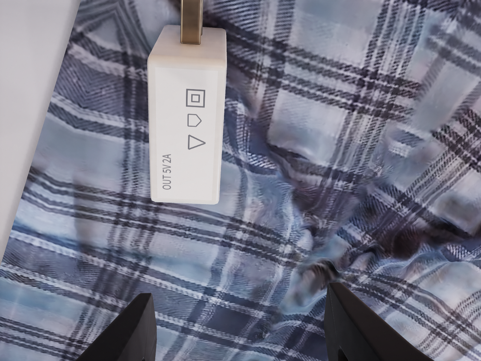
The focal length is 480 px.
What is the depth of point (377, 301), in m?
0.246
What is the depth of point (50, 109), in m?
0.189
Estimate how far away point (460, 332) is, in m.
0.259
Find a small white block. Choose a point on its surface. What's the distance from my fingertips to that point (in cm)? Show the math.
Where the fingertips would meet: at (239, 308), depth ≈ 11.5 cm
Small white block: at (186, 154), depth ≈ 15.0 cm
Forward = object depth − fingertip depth = 15.0 − 11.5 = 3.5 cm
Right of the fingertips ≈ -1.7 cm
Down from the fingertips ≈ -3.9 cm
Total distance = √(forward² + right² + down²) = √(3.5² + (-1.7)² + (-3.9)²) = 5.5 cm
